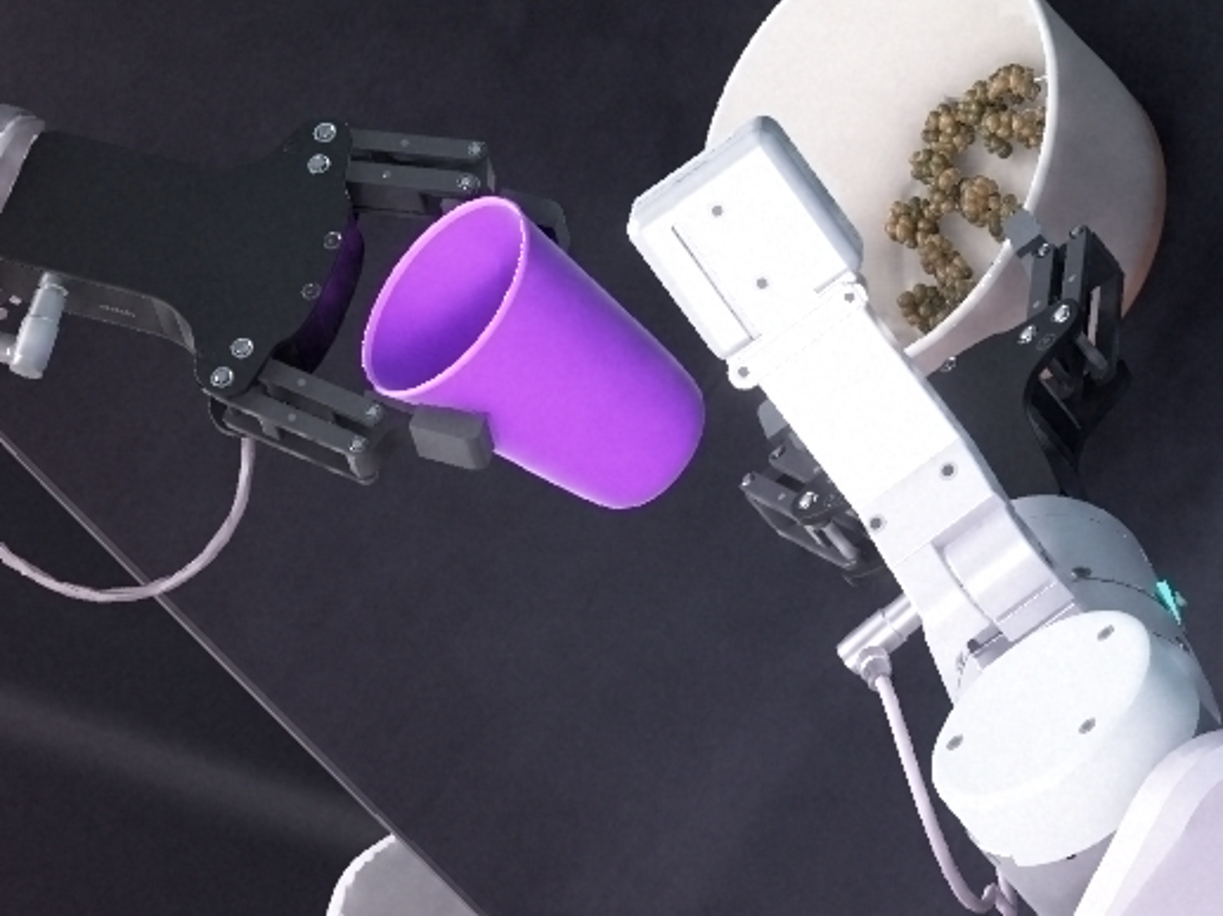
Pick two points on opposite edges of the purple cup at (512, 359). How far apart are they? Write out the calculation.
Physical size ~ 9.6 cm
Edge pixels: (404, 257), (656, 496)
Size in the image = sqrt((656 - 404)**2 + (496 - 257)**2) = 347 px
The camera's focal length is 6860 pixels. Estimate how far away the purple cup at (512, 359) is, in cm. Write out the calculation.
Distance from the camera = focal length * physical size / size in the image = 6860 * 9.6 / 347 = 189.8 cm
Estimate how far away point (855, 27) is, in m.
1.945
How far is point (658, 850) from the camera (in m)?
1.977
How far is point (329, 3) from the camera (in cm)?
218.6
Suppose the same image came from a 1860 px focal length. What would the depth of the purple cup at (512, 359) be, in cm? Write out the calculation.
Distance from the camera = focal length * physical size / size in the image = 1860 * 9.6 / 347 = 51.5 cm
